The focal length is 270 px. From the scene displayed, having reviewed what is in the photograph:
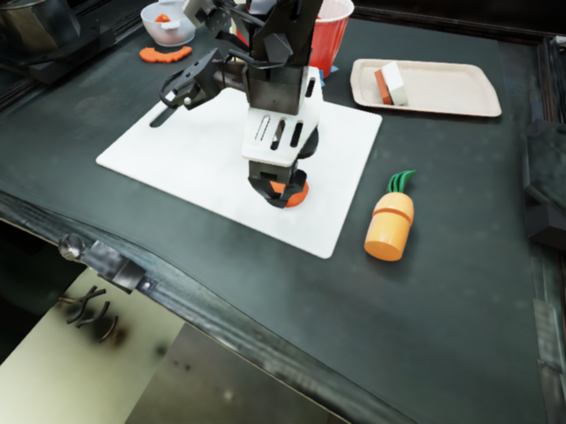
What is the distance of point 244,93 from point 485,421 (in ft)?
1.665

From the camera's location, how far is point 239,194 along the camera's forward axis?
1.176ft

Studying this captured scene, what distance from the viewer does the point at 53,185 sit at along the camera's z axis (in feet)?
1.145

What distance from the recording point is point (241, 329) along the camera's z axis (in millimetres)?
271

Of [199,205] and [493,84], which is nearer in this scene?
[199,205]

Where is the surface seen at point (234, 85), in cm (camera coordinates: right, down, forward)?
(-4.5, -11.3, 24.0)

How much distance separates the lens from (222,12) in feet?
0.993

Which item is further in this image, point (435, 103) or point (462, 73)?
point (462, 73)

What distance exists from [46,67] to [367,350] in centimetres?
67.3

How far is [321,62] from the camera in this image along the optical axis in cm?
48.5

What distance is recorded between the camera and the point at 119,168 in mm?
368

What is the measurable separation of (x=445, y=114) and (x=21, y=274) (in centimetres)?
119.2

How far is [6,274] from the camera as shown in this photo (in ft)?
2.362

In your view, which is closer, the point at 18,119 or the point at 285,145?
the point at 285,145

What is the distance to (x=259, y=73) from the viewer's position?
8.95 inches

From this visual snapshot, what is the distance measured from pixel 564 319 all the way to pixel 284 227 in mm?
281

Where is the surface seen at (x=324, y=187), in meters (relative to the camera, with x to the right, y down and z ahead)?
(0.051, -0.033, 0.375)
